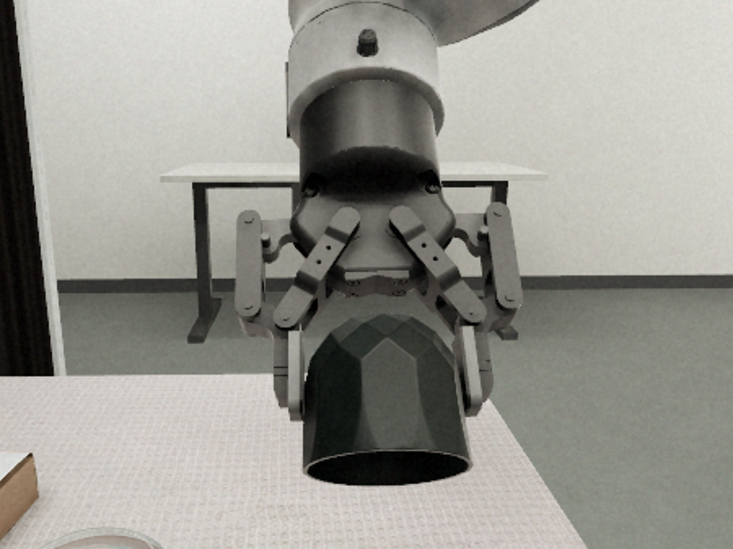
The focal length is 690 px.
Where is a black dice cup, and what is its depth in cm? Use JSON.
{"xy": [355, 427], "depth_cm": 27.3}
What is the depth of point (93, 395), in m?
0.745
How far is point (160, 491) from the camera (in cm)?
55.3
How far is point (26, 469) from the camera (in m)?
0.523
